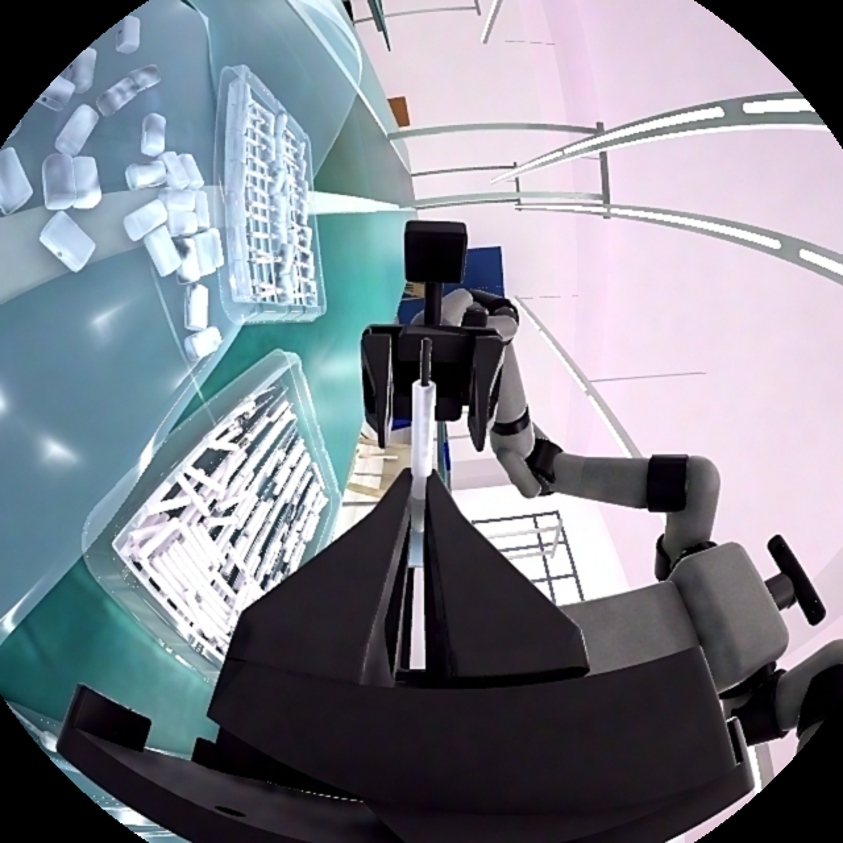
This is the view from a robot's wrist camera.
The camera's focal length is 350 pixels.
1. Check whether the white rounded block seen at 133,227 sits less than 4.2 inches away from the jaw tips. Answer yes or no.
no
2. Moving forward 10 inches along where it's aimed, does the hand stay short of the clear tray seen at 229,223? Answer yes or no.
no
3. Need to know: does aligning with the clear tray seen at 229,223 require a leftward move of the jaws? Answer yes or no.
yes
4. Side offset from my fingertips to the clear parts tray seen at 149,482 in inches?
left: 5.7 inches
